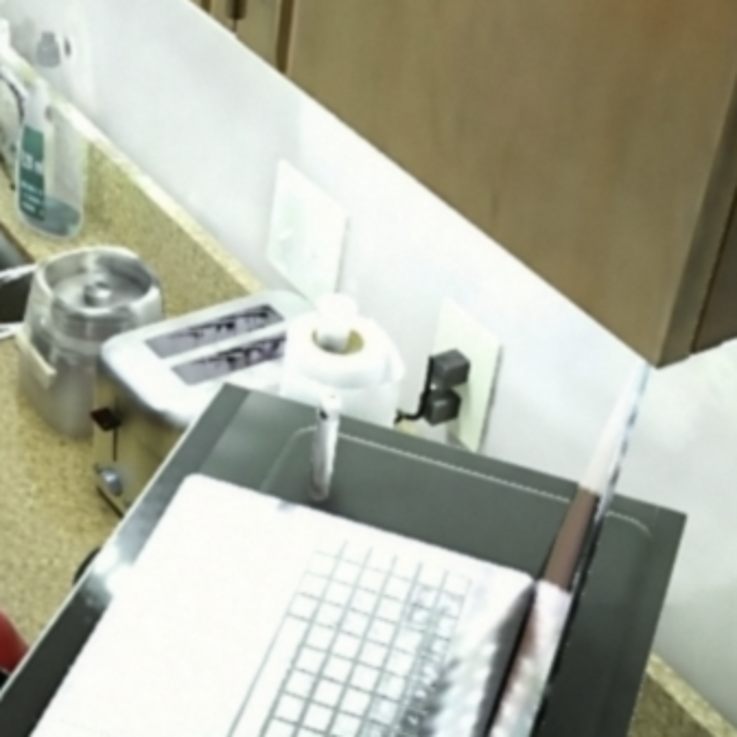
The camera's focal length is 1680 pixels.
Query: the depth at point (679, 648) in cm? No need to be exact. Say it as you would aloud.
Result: one hundred thirty-five centimetres
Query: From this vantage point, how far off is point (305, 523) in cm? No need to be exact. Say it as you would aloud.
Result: one hundred eleven centimetres
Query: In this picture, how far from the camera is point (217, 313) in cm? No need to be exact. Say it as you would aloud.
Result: one hundred fifty-eight centimetres
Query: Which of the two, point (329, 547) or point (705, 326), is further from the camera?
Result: point (329, 547)
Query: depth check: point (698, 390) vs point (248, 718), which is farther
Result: point (698, 390)
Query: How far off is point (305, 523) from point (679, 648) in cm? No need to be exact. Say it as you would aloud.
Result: thirty-nine centimetres
